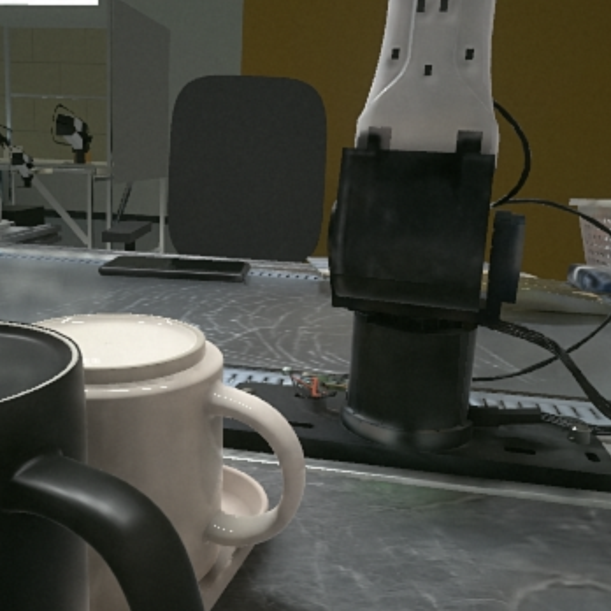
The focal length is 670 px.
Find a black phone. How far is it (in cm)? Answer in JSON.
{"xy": [197, 267], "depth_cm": 76.4}
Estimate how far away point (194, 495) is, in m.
0.225
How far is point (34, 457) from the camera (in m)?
0.141
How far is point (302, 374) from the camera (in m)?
0.444
